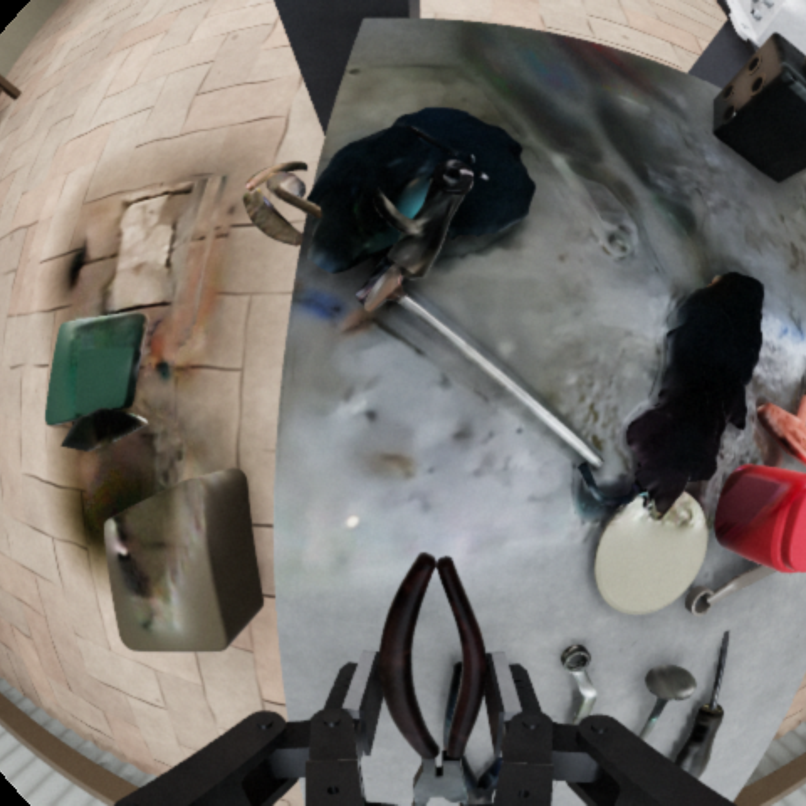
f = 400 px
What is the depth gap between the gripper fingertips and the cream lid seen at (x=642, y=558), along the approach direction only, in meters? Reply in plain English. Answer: The axial distance from the jaws to the cream lid seen at (x=642, y=558) is 0.088 meters.
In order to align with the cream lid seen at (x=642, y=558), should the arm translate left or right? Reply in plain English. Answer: Aligning the TCP with the cream lid seen at (x=642, y=558) requires a shift to the right.
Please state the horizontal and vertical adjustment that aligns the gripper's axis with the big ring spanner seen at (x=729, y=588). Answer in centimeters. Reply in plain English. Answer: In the end effector's frame, pointing the fingers straight at the big ring spanner seen at (x=729, y=588) calls for a shift of 19.9 centimeters right and 2.3 centimeters down.
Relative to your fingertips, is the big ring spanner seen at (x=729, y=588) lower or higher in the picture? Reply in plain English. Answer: The big ring spanner seen at (x=729, y=588) is higher in the picture.
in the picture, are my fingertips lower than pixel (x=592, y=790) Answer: Nope.
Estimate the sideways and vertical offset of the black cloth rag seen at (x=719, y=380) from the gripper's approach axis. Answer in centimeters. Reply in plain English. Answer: The alignment correction needed for the black cloth rag seen at (x=719, y=380) in the end effector's frame is 17.7 centimeters right and 11.8 centimeters up.
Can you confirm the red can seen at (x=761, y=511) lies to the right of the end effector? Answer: yep
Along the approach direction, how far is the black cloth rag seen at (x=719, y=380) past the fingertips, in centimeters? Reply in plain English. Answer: For the fingertips to be even with the black cloth rag seen at (x=719, y=380), the arm must advance 8.2 centimeters.
